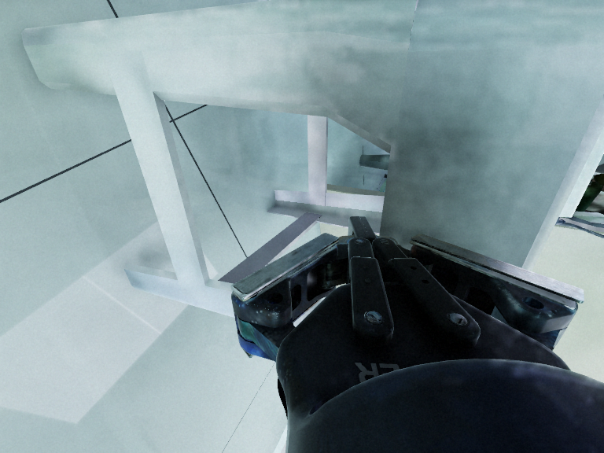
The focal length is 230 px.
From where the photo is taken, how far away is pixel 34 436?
309 mm

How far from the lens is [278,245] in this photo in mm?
424

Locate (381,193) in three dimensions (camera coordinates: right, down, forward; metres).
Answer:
(0.238, -0.097, 0.697)

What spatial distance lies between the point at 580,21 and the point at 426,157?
0.225 ft

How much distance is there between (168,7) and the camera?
0.330m

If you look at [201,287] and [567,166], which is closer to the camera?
[567,166]

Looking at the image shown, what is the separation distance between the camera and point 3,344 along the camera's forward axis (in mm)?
267

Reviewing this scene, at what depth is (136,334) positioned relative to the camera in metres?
0.393

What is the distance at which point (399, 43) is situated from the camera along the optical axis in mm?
112

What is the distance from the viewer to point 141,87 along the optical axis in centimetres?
18.3

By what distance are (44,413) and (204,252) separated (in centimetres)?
29.3

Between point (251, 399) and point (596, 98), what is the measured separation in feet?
3.082

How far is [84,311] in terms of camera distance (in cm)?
32.5

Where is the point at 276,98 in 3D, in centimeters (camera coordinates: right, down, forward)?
(-1.6, -8.0, 14.6)

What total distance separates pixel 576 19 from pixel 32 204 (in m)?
0.446

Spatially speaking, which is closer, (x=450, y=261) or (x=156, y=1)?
(x=450, y=261)
